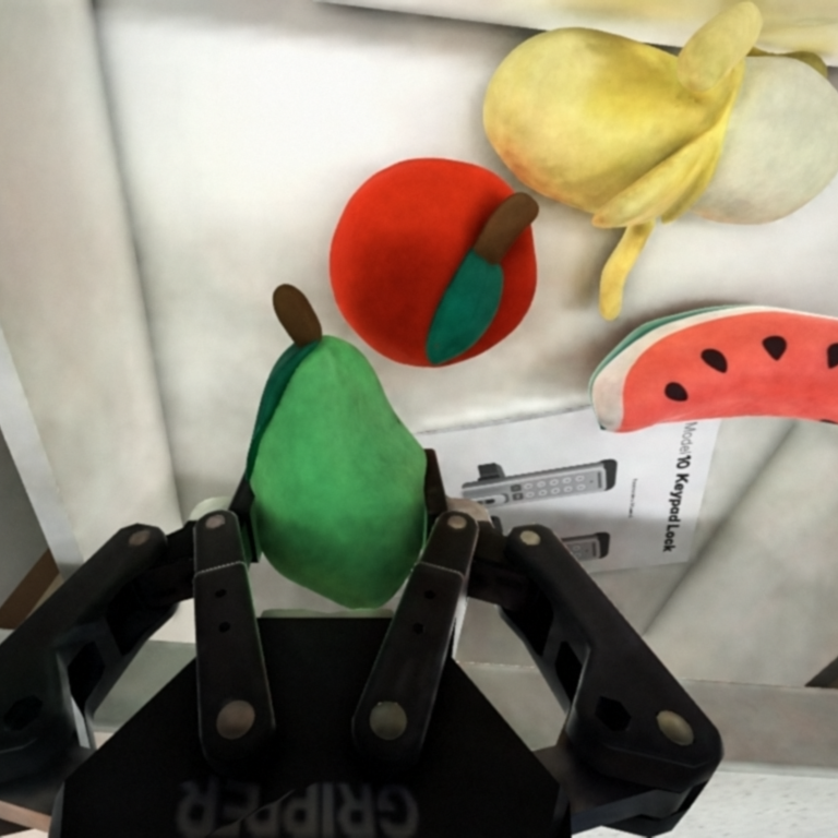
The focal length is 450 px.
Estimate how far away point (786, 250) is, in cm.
21.2
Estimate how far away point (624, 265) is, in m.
0.193
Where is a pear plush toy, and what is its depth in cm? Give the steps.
Pixel: (350, 498)
Edges: (331, 599), (340, 338)
Apparent span = sqrt((340 - 331)^2 + (599 - 338)^2) = 261 px
Real span ≈ 7.5 cm
Depth = focal length * real span / apparent span = 450 * 7.5 / 261 = 12.9 cm
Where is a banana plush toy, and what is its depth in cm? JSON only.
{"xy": [704, 146], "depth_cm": 14.0}
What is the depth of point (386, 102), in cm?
18.4
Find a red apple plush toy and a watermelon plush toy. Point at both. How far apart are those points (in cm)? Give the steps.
Red apple plush toy: at (418, 254), depth ≈ 14.3 cm
Watermelon plush toy: at (706, 373), depth ≈ 19.4 cm
Difference in the image plane ≈ 13.3 cm
Depth difference = 19.4 - 14.3 = 5.1 cm
Total distance = sqrt(difference in the image plane^2 + depth difference^2) = sqrt(13.3^2 + 5.1^2) = 14.2 cm
